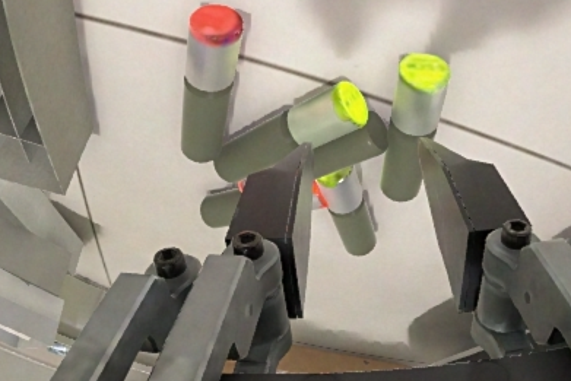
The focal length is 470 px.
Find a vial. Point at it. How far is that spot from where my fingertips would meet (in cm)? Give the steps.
Where the fingertips would meet: at (365, 148), depth ≈ 13.9 cm
Vial: at (421, 89), depth ≈ 15.9 cm
Forward = object depth − fingertip depth = 15.9 − 13.9 = 2.0 cm
Right of the fingertips ≈ 2.2 cm
Down from the fingertips ≈ -2.1 cm
Total distance = √(forward² + right² + down²) = √(2.0² + 2.2² + (-2.1)²) = 3.6 cm
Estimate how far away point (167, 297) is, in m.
0.065
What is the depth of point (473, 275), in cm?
8.4
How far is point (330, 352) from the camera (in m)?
0.548
